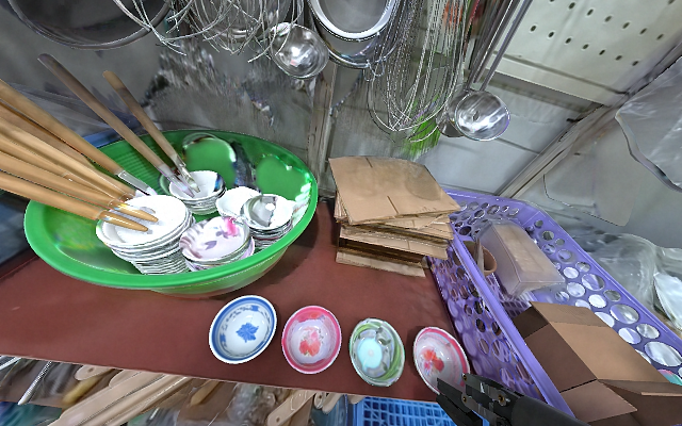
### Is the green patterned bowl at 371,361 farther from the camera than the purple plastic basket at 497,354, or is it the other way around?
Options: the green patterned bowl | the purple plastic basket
the purple plastic basket

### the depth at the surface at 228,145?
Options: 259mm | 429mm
429mm

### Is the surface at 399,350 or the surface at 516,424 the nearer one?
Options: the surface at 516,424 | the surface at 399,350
the surface at 516,424

